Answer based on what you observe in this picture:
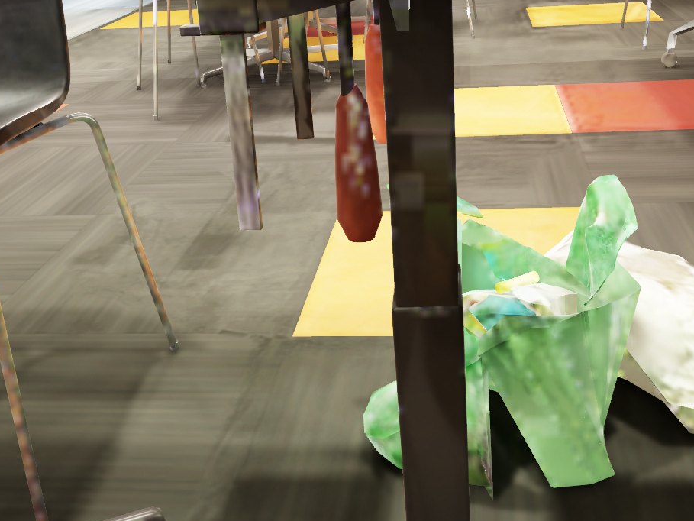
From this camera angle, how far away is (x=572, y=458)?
1105 millimetres

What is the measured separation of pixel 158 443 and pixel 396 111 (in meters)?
0.835

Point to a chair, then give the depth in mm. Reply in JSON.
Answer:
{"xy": [16, 13], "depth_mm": 1258}

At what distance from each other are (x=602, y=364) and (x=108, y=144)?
6.769 feet

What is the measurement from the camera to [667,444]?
1.195 meters

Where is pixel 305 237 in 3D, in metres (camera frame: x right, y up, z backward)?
(-0.094, 0.050, -1.969)

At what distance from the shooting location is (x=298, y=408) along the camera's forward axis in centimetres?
134.3

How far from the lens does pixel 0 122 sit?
1263mm

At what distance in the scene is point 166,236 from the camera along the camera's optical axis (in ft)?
6.686

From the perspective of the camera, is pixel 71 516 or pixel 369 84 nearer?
pixel 369 84

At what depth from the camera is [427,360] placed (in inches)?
26.64

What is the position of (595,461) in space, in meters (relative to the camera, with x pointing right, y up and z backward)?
(0.317, -0.256, -1.121)

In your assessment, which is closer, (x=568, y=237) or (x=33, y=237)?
(x=568, y=237)

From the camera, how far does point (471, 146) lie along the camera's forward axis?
2.511 metres

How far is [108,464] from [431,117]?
0.849 meters

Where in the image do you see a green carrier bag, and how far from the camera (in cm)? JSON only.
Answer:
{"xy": [554, 364], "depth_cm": 104.5}

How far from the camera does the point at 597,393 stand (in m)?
1.122

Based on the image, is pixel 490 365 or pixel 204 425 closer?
pixel 490 365

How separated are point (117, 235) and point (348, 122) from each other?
1.622 metres
